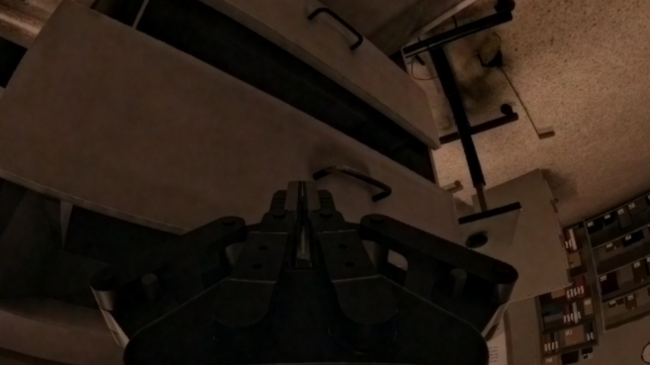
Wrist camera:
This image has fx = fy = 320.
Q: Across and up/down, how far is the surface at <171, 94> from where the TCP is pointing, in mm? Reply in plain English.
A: 98 millimetres left and 50 millimetres up, then it's aligned.
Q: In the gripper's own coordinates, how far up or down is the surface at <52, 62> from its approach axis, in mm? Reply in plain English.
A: Around 82 millimetres up, I think.
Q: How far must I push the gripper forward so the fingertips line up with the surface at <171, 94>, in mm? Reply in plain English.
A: Looks like 83 millimetres.
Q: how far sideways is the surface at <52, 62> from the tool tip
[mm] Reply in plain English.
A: About 168 millimetres left, I think.
